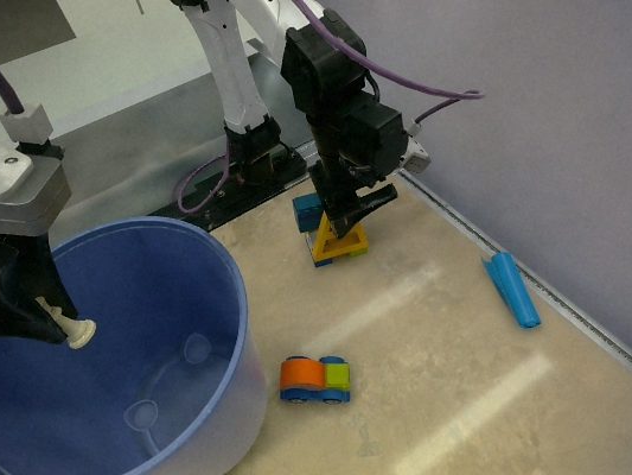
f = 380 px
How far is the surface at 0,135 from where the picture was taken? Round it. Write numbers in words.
One hundred centimetres
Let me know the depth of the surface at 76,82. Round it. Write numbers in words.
One hundred fourteen centimetres
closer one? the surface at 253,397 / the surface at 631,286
The surface at 253,397
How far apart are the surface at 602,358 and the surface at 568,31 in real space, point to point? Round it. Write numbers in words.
Forty-three centimetres
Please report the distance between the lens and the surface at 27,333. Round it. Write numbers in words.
Twenty-nine centimetres
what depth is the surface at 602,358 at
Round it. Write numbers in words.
Fifty-six centimetres
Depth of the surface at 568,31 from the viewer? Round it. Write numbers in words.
Forty-six centimetres
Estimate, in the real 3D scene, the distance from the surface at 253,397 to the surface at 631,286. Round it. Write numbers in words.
Fifty-three centimetres
